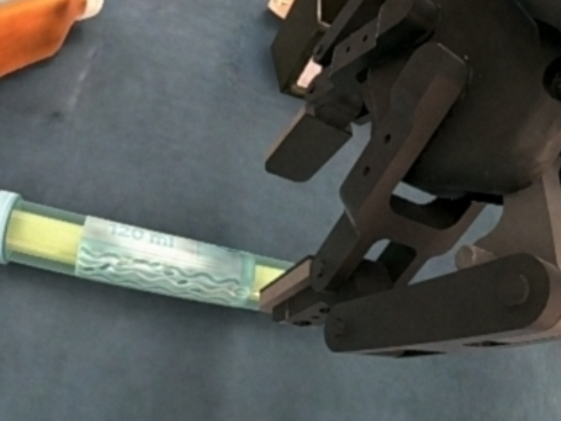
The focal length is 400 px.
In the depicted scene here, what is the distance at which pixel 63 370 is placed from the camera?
14.9 cm

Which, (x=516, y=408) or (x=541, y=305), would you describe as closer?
(x=541, y=305)

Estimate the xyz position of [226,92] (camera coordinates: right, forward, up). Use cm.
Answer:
(-4.0, 28.9, 8.8)

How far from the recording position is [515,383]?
10.99 inches

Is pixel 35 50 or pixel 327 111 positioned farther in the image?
pixel 35 50

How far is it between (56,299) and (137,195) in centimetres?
7.3

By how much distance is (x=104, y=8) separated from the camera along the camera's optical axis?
278 mm

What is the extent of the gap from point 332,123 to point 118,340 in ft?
0.438

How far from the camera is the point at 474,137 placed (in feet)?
0.230

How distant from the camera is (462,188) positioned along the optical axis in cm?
7.7

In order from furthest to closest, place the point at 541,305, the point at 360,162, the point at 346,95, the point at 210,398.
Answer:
1. the point at 210,398
2. the point at 346,95
3. the point at 360,162
4. the point at 541,305

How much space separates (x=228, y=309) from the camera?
0.203 m

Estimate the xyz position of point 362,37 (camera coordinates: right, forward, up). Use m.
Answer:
(0.024, 0.111, 0.052)

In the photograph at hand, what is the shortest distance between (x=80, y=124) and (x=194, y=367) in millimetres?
153

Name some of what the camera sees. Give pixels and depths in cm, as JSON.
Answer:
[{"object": "yellow cyan tube", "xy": [92, 246], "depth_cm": 15.6}]

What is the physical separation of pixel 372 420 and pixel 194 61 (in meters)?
0.277

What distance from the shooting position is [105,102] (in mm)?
233

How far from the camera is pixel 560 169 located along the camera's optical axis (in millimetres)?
66
